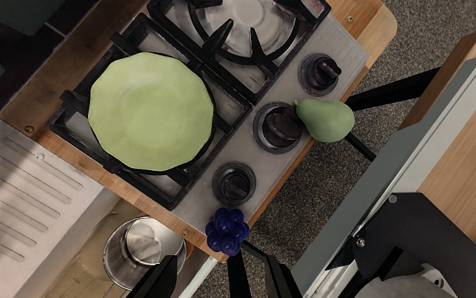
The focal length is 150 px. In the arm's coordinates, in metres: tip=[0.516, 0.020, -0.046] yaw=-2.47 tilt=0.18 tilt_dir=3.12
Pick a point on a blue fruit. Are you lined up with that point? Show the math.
Blue fruit: at (225, 231)
Spot straight below the gripper: (219, 239)
Error right in the image ≈ 0.005 m
Error up in the image ≈ 0.006 m
Image right, in the arm's axes = (cos(yaw), sin(yaw)) = (cos(-2.47), sin(-2.47)) = (-0.783, -0.622)
Image up, in the arm's axes = (-sin(yaw), cos(yaw)) = (0.622, -0.783)
Move = error right · image right + error up · image up = 0.005 · (-0.783, -0.622) + 0.006 · (0.622, -0.783) = (0.000, -0.008) m
Target = tip + move = (0.516, 0.020) + (0.000, -0.008) = (0.516, 0.012) m
Length of the move = √(0.000² + (-0.008)²) = 0.008 m
Lined up (within 0.02 m)? 0.008 < 0.02, so yes
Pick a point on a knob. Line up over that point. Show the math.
Knob: at (233, 186)
Spot straight below the gripper: (219, 239)
Error right in the image ≈ 0.013 m
Error up in the image ≈ 0.046 m
Image right, in the arm's axes = (cos(yaw), sin(yaw)) = (cos(-2.47), sin(-2.47)) = (-0.783, -0.622)
Image up, in the arm's axes = (-sin(yaw), cos(yaw)) = (0.622, -0.783)
Move = error right · image right + error up · image up = 0.013 · (-0.783, -0.622) + 0.046 · (0.622, -0.783) = (0.018, -0.044) m
Target = tip + move = (0.516, 0.020) + (0.018, -0.044) = (0.534, -0.024) m
Length of the move = √(0.018² + (-0.044)²) = 0.048 m
Already lined up (within 0.02 m)? 0.048 ≥ 0.02, so no
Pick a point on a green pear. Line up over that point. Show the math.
Green pear: at (338, 121)
Spot straight below the gripper: (219, 239)
Error right in the image ≈ 0.107 m
Error up in the image ≈ 0.108 m
Image right, in the arm's axes = (cos(yaw), sin(yaw)) = (cos(-2.47), sin(-2.47)) = (-0.783, -0.622)
Image up, in the arm's axes = (-sin(yaw), cos(yaw)) = (0.622, -0.783)
Move = error right · image right + error up · image up = 0.107 · (-0.783, -0.622) + 0.108 · (0.622, -0.783) = (-0.017, -0.151) m
Target = tip + move = (0.516, 0.020) + (-0.017, -0.151) = (0.499, -0.131) m
Length of the move = √((-0.017)² + (-0.151)²) = 0.152 m
Already lined up (within 0.02 m)? 0.152 ≥ 0.02, so no
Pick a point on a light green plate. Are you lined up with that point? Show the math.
Light green plate: at (151, 120)
Spot straight below the gripper: (219, 239)
Error right in the image ≈ -0.059 m
Error up in the image ≈ 0.107 m
Image right, in the arm's axes = (cos(yaw), sin(yaw)) = (cos(-2.47), sin(-2.47)) = (-0.783, -0.622)
Image up, in the arm's axes = (-sin(yaw), cos(yaw)) = (0.622, -0.783)
Move = error right · image right + error up · image up = -0.059 · (-0.783, -0.622) + 0.107 · (0.622, -0.783) = (0.113, -0.047) m
Target = tip + move = (0.516, 0.020) + (0.113, -0.047) = (0.629, -0.027) m
Length of the move = √(0.113² + (-0.047)²) = 0.122 m
Lined up (within 0.02 m)? 0.122 ≥ 0.02, so no
